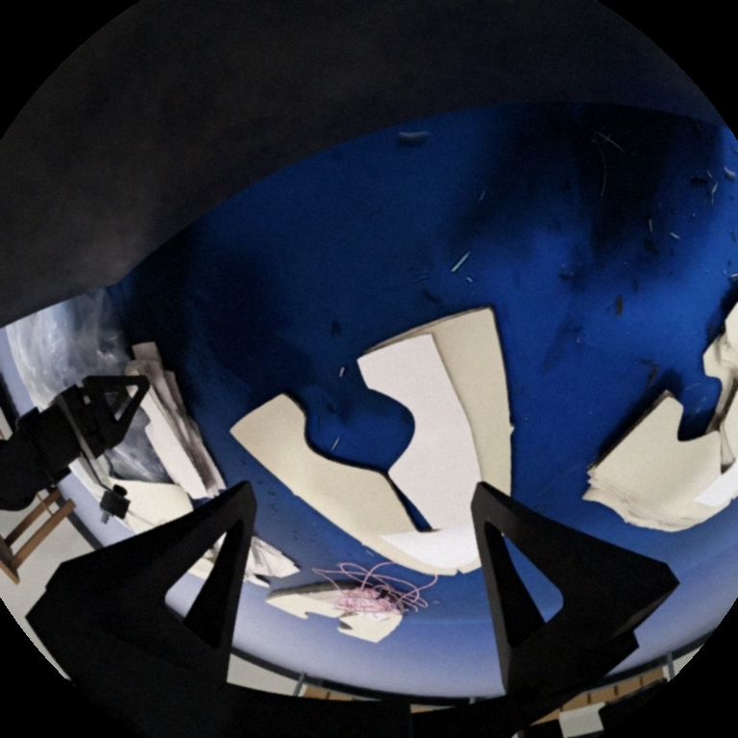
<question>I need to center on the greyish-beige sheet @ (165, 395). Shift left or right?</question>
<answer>left</answer>
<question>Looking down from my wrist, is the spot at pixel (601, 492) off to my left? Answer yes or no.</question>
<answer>no</answer>
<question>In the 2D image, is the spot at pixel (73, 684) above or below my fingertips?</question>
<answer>below</answer>
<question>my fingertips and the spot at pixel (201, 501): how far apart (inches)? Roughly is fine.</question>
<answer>16 in</answer>
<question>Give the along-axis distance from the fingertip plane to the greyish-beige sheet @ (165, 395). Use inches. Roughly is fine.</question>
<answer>6 in</answer>
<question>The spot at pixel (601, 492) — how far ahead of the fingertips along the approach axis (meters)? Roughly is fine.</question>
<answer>0.07 m</answer>
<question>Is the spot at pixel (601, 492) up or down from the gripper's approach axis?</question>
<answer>down</answer>
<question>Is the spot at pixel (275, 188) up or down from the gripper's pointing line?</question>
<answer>up</answer>
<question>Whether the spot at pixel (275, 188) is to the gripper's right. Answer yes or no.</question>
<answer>no</answer>
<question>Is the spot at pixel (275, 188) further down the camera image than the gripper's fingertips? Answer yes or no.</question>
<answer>no</answer>
